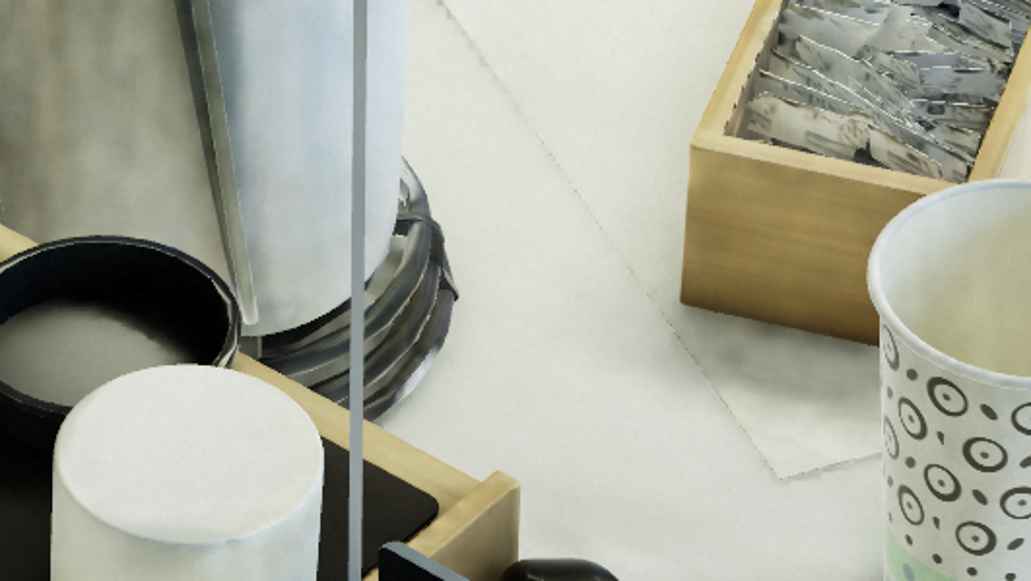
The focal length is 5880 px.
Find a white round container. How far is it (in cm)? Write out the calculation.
Location: (233, 521)
Edge pixels: (52, 520), (319, 526)
Apparent size = sqrt((319 - 52)^2 + (526 - 520)^2) = 267 px
Actual size ≈ 6.1 cm
Depth = focal length * actual size / apparent size = 5880 * 6.1 / 267 = 134.3 cm
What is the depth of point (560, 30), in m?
1.856
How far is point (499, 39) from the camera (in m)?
1.853
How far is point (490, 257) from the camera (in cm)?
177.4
